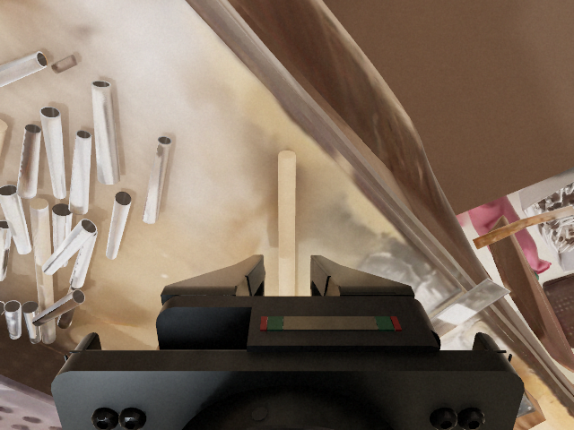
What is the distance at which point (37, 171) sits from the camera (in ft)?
0.569

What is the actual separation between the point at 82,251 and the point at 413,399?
0.172m

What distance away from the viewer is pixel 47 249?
20.0 cm

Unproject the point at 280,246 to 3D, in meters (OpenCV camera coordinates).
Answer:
(-0.003, 0.015, 0.195)

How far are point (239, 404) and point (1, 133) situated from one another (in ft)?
0.480

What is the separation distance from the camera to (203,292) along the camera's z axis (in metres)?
0.110

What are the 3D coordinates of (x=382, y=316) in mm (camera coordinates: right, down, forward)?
(23, 25, 99)

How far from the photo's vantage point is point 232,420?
81mm

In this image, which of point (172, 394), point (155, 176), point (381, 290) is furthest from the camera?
point (155, 176)

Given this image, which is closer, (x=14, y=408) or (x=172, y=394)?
(x=172, y=394)

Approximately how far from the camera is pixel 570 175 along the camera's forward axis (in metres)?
0.873

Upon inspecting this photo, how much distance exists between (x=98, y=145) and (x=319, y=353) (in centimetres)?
12.4

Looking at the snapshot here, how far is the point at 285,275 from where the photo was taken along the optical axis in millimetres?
205

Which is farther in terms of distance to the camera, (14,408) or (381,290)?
(14,408)

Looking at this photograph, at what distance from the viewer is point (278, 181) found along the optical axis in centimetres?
17.4

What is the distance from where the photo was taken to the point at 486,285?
218 millimetres
